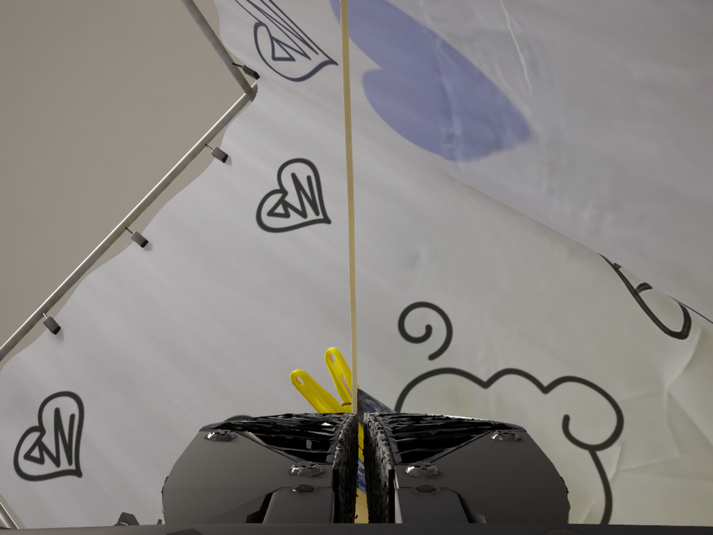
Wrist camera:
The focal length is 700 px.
camera distance pixel (112, 237) minus the yellow clip @ (315, 393): 61.1 cm
pixel (225, 480) camera distance: 9.7 cm
pixel (322, 490) distance from lens: 9.3 cm
line length the yellow clip @ (315, 393) to pixel (339, 506): 22.0 cm
nearer the camera, pixel (348, 152) or pixel (339, 506): pixel (339, 506)
depth reading for pixel (305, 508): 8.7 cm
Distance (pixel (348, 152), pixel (403, 415)): 11.5 cm
3D dist pixel (322, 490) to pixel (225, 480): 1.4 cm
